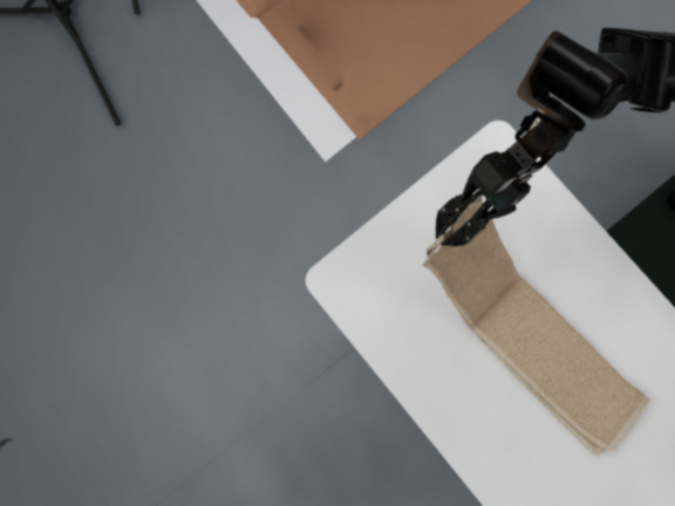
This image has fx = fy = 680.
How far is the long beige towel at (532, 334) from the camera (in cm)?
150.5
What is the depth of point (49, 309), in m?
2.35
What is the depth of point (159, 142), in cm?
242.5
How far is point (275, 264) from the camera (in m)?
2.35
